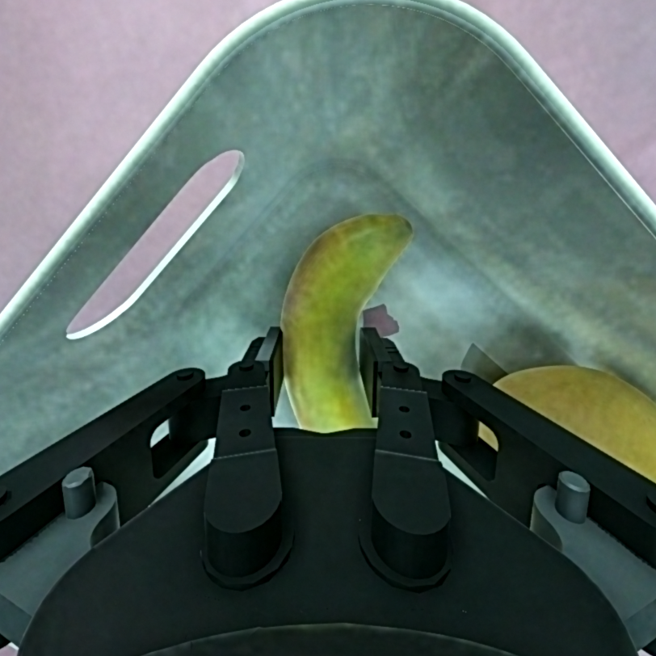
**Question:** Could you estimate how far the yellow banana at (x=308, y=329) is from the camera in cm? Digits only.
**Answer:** 13.5

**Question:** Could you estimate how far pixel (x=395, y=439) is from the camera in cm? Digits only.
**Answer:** 7.5

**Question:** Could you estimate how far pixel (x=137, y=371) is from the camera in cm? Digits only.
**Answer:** 14.2

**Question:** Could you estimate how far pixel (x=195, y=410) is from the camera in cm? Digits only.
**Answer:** 10.5

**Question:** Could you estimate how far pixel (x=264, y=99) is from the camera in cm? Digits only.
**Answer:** 6.3

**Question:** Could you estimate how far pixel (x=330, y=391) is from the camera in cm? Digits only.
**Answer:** 14.5

